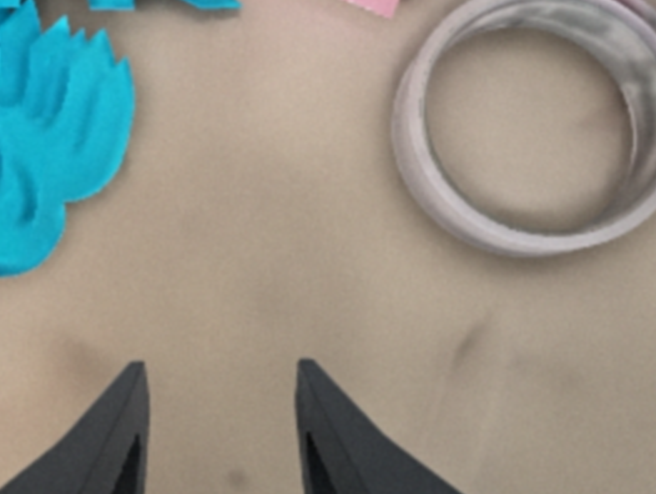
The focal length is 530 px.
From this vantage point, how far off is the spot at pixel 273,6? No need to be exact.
Roughly 0.21 m.

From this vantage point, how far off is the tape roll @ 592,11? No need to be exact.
Roughly 0.21 m.

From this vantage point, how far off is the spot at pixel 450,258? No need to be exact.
Roughly 0.20 m.

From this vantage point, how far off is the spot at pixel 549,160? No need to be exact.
Roughly 0.22 m.

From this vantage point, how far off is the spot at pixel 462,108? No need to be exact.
Roughly 0.21 m.

